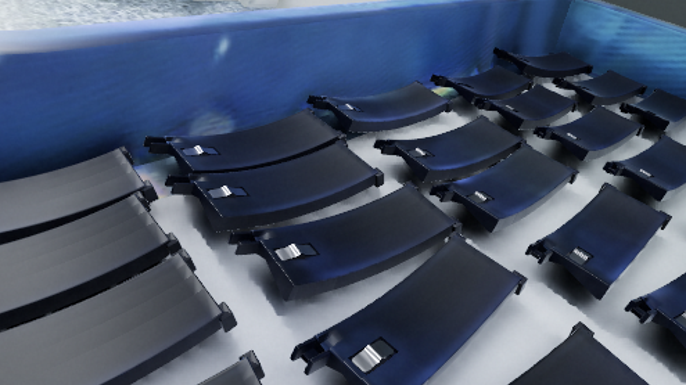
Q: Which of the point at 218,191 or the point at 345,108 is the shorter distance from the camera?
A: The point at 218,191
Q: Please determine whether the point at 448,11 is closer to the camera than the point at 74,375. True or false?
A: False
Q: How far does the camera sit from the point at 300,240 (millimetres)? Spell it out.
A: One hundred fifteen millimetres
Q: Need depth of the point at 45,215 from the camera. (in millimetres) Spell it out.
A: One hundred twelve millimetres
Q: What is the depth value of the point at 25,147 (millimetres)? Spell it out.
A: One hundred twenty-one millimetres
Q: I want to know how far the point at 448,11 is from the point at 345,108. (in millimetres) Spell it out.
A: Seventy-seven millimetres
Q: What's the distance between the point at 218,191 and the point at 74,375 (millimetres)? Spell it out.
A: Fifty-one millimetres
